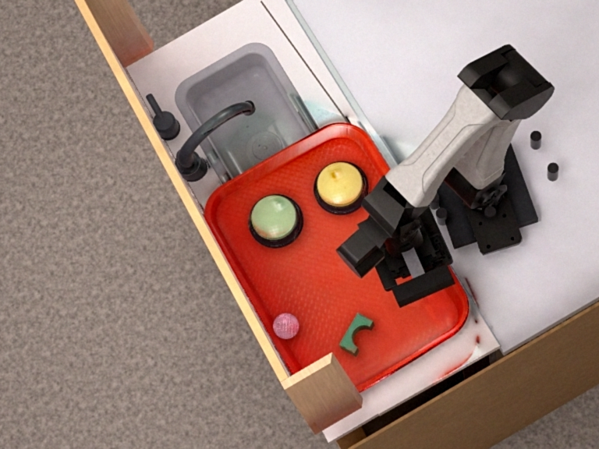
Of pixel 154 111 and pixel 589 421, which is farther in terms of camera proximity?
pixel 589 421

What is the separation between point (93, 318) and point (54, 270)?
13.6 centimetres

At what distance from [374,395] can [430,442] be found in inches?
13.46

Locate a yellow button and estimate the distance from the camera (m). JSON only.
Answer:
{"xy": [333, 192], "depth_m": 2.857}

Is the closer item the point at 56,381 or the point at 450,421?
the point at 450,421

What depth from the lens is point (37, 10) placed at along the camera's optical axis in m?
3.88

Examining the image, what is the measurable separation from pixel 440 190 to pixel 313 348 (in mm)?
325

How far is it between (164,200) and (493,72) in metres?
1.36

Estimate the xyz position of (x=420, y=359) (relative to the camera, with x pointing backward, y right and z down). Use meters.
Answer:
(-2.810, 0.190, 0.212)

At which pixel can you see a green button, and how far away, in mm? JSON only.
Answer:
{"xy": [278, 219], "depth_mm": 2855}

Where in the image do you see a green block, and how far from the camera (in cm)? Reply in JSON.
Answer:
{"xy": [360, 321], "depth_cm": 280.1}

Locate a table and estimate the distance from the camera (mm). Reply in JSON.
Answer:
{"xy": [281, 36], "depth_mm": 2992}

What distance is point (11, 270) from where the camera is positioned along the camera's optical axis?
12.208 feet

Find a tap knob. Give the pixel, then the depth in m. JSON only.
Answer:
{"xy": [161, 122], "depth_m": 2.928}

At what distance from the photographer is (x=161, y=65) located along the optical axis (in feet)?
9.86

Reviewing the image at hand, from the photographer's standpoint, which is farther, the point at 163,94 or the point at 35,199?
the point at 35,199

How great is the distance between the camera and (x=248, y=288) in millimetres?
2854

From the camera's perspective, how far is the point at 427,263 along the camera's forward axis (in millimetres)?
2693

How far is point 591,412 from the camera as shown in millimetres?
3493

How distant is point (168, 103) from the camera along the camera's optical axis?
2.98m

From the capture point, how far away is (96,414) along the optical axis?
11.852ft

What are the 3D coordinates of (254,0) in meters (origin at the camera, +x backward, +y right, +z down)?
(-3.016, -0.076, -0.378)
